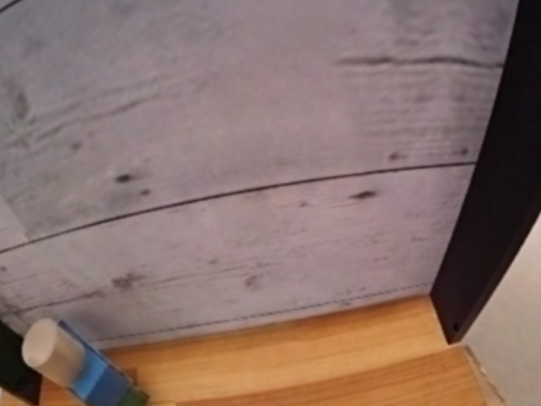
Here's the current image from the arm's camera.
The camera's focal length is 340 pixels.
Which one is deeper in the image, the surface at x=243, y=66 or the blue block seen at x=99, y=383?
the blue block seen at x=99, y=383
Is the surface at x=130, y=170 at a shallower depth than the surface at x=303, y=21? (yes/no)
no
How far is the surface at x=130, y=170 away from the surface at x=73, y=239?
2.2in
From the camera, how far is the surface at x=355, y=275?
8.1in
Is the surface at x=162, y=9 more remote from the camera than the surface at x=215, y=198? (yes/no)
no
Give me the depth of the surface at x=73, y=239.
6.3in
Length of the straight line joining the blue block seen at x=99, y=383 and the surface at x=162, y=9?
7.1in
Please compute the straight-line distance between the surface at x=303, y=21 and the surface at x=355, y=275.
6.0in
